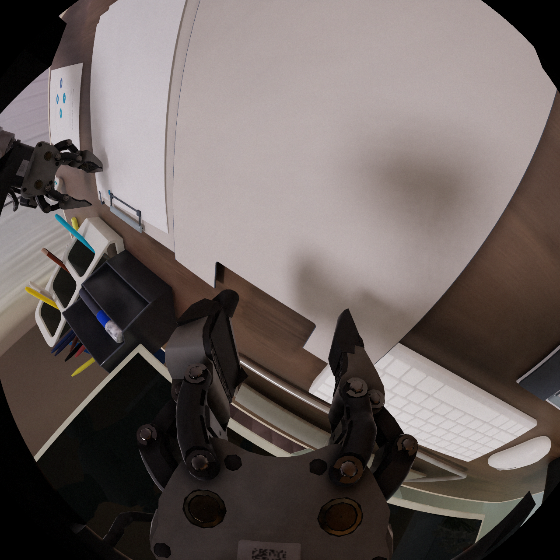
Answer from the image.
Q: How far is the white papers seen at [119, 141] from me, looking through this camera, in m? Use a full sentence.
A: From where the picture was taken, the white papers seen at [119, 141] is about 0.213 metres away.
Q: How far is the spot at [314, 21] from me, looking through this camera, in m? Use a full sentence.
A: From where the picture was taken, the spot at [314, 21] is about 0.074 metres away.
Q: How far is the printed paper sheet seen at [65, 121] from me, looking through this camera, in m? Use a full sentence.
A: From where the picture was taken, the printed paper sheet seen at [65, 121] is about 0.264 metres away.
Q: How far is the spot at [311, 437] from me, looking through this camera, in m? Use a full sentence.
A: From where the picture was taken, the spot at [311, 437] is about 0.365 metres away.
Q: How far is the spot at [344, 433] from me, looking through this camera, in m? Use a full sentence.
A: From where the picture was taken, the spot at [344, 433] is about 0.064 metres away.
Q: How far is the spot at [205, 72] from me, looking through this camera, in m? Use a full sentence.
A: From where the picture was taken, the spot at [205, 72] is about 0.121 metres away.
